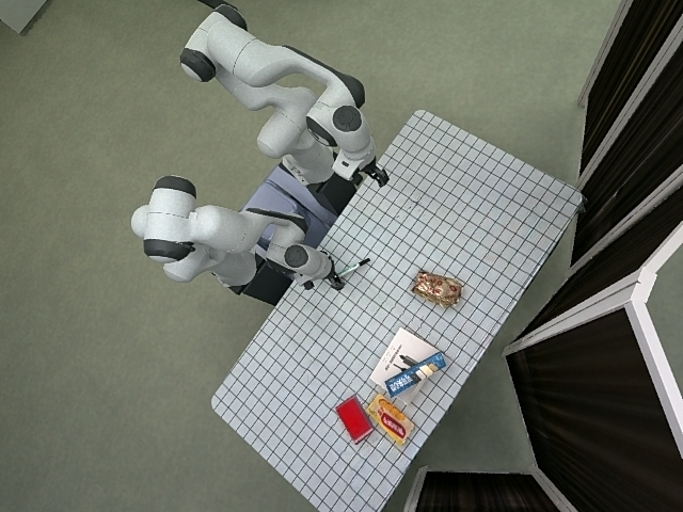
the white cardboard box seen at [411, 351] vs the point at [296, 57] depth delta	1 foot
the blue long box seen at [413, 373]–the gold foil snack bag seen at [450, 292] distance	1 foot
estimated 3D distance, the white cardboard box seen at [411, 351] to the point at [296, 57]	3 feet
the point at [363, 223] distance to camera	6 feet
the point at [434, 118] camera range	6 feet
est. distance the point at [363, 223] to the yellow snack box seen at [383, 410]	2 feet
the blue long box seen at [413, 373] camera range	5 feet
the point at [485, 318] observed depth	5 feet
